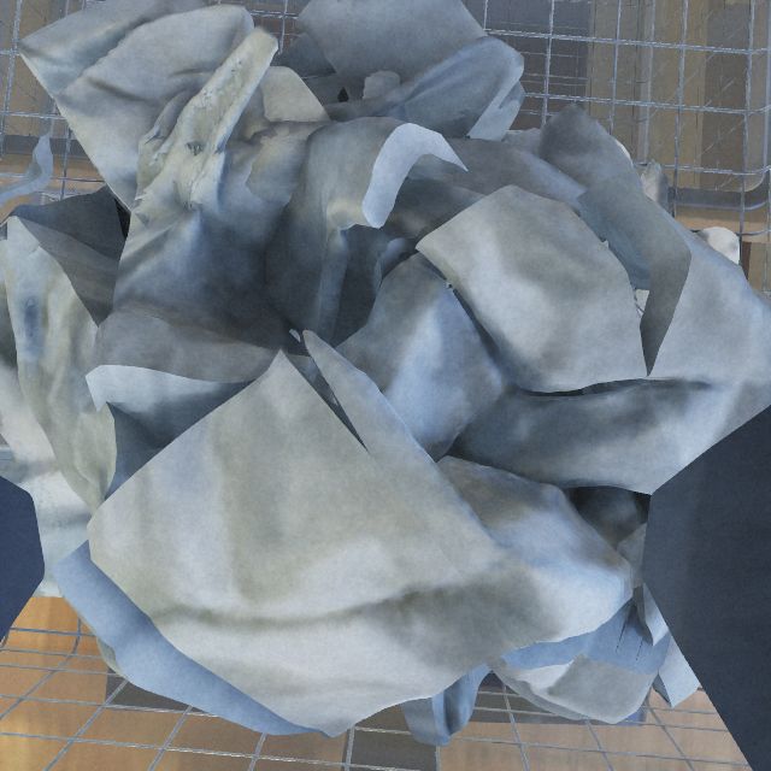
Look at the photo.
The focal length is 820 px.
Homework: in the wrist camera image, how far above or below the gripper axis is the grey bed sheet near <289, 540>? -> 58 millimetres down
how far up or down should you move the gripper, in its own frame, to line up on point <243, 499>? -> 53 millimetres down
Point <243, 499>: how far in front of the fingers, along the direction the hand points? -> 105 millimetres
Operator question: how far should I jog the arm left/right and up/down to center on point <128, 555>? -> 66 millimetres left and 71 millimetres down
